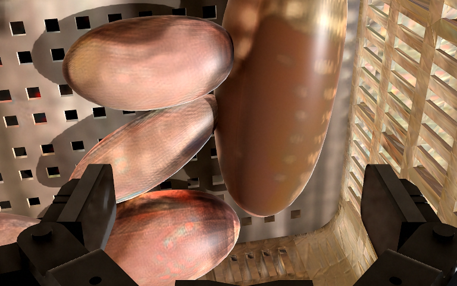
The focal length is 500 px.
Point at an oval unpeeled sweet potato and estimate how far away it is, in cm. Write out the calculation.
Position in the image: (119, 78)
Edges: (61, 72), (233, 54)
Span in the image = √((233 - 61)² + (72 - 54)²) = 173 px
True span ≈ 9.9 cm
Distance from the camera = focal length × true span / span in the image = 500 × 9.9 / 173 = 28.6 cm
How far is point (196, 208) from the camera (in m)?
0.337
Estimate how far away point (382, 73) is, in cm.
30.2
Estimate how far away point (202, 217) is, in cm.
33.6
